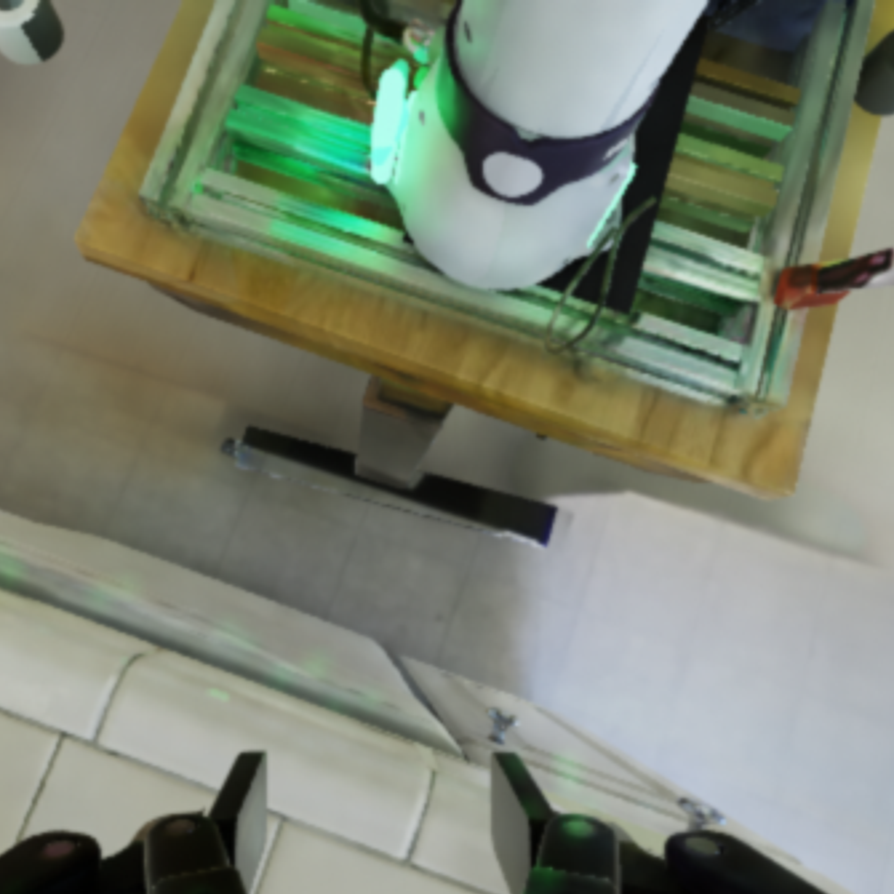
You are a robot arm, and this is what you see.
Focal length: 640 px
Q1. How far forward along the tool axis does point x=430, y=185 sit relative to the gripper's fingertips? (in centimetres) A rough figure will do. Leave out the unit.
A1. 25

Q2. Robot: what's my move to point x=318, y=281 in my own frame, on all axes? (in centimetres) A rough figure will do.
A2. 4 to the left, 25 up and 34 forward

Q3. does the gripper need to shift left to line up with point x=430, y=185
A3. no

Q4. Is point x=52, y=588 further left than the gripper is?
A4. yes

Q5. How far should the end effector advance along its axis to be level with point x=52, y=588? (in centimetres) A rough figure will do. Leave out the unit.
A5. 22

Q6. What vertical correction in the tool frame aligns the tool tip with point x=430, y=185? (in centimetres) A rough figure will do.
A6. 28 up

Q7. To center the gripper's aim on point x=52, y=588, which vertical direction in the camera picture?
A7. up

